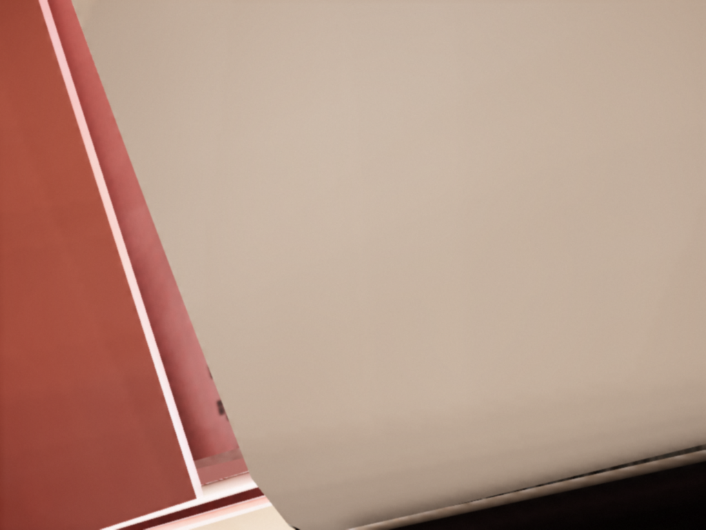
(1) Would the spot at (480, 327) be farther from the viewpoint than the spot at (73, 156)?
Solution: no
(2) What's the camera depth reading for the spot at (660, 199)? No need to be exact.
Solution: 17 inches
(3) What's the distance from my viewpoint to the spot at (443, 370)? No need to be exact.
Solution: 19 inches
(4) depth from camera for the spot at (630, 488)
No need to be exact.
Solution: 18 inches
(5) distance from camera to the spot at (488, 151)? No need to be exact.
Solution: 18 inches
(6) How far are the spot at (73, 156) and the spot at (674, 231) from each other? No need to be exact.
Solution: 8 inches
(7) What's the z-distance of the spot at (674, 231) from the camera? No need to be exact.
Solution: 17 inches
